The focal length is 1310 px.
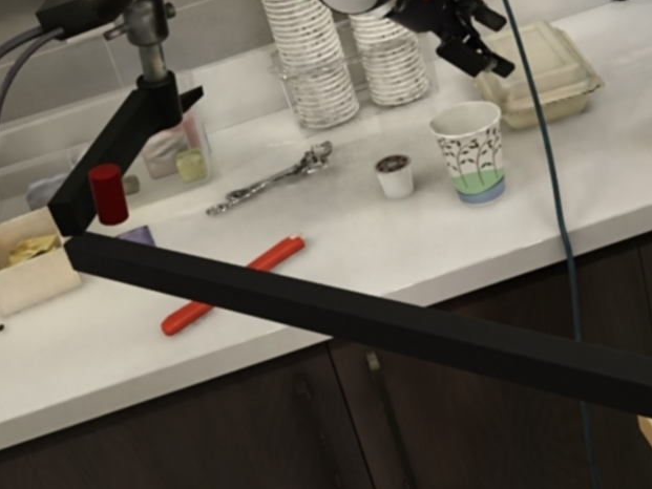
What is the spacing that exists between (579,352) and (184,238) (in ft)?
3.590

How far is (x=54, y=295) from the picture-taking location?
1.737 meters

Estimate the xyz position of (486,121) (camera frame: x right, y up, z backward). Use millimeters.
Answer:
(203, 156, -1641)

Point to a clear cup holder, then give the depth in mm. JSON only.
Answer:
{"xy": [311, 105], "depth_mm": 1913}

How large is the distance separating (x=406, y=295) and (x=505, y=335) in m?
0.773

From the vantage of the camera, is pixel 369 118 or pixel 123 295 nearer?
pixel 123 295

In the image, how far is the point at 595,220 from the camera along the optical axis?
1.545 metres

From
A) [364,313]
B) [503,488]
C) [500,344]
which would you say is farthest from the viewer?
[503,488]

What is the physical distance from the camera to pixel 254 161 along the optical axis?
1.921 metres

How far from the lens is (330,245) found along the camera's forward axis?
1.662 metres

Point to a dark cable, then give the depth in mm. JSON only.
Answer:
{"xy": [560, 213], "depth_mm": 1544}

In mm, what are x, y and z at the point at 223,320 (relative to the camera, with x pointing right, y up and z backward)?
(-124, -91, -1580)

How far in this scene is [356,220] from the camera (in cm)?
169.5

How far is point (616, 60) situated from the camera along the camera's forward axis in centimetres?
188.3

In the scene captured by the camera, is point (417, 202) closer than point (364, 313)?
No

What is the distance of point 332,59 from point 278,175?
0.663ft

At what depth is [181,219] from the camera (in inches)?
71.93

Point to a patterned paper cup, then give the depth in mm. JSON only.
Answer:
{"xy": [471, 127], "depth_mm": 1654}

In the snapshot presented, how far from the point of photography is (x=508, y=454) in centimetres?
170.6

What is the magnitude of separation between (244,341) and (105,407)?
180 mm
